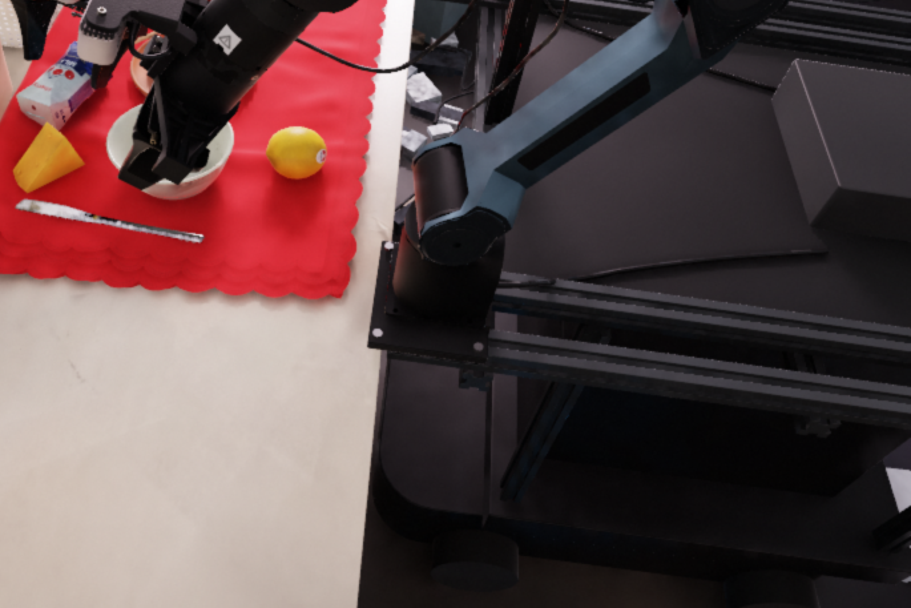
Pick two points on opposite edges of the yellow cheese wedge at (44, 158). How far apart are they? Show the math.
Real span ≈ 6.8 cm
Edges: (15, 179), (69, 141)
Span in pixels = √((69 - 15)² + (179 - 141)²) = 66 px
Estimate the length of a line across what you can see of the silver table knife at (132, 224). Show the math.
Real span ≈ 19.4 cm
Edges: (18, 203), (203, 238)
Span in pixels = √((203 - 18)² + (238 - 203)²) = 188 px
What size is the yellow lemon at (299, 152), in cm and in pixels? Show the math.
Real span ≈ 6.5 cm
Edges: (266, 152), (327, 152)
Span in pixels = 327 - 266 = 61 px
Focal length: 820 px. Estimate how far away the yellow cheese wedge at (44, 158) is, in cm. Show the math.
Distance = focal length · real span / span in pixels = 820 · 6.8 / 66 = 84.5 cm
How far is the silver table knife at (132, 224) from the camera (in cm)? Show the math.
Distance = focal length · real span / span in pixels = 820 · 19.4 / 188 = 84.6 cm
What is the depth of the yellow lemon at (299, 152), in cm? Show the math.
Distance = focal length · real span / span in pixels = 820 · 6.5 / 61 = 87.4 cm
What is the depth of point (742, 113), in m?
1.075
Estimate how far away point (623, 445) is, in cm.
120.2
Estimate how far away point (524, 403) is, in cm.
125.2
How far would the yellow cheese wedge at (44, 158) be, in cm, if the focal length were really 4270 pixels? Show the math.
Distance = focal length · real span / span in pixels = 4270 · 6.8 / 66 = 439.9 cm
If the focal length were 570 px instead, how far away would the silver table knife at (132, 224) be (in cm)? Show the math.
Distance = focal length · real span / span in pixels = 570 · 19.4 / 188 = 58.8 cm
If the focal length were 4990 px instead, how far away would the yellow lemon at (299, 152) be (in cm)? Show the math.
Distance = focal length · real span / span in pixels = 4990 · 6.5 / 61 = 531.7 cm
